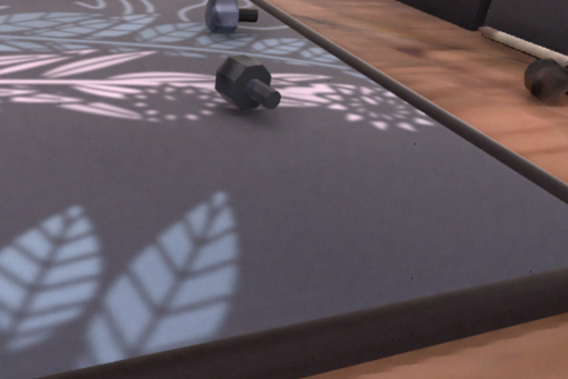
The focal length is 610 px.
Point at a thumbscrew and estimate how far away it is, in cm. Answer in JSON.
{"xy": [223, 12], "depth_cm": 17.0}
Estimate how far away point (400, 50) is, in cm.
19.4
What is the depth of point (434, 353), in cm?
7.7
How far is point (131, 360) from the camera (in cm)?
6.6
